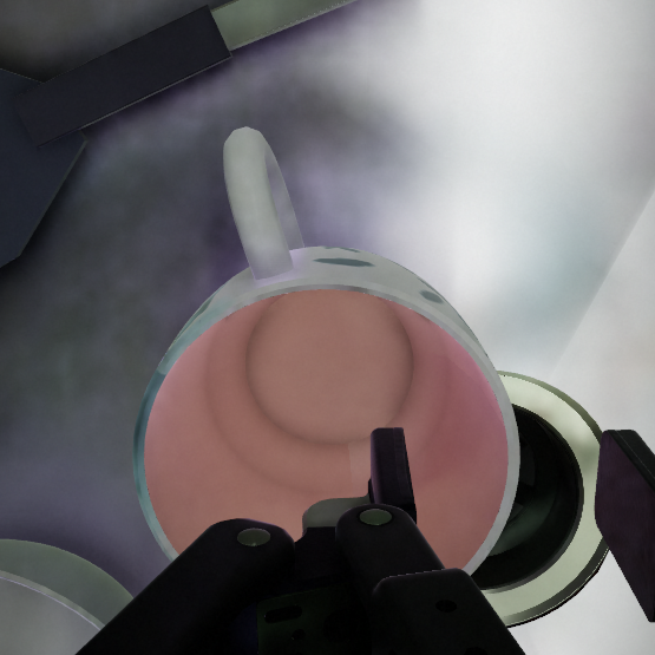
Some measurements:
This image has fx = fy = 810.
In this image, the depth of the spot at (419, 424) is roughly 28.1 cm.
In camera coordinates, the dark grey spatula @ (28, 115) has a depth of 26.3 cm.
Between the spot at (4, 320) and the dark grey spatula @ (28, 115), the distance is 7.5 cm.
The scene depth at the spot at (274, 424) is 29.3 cm.
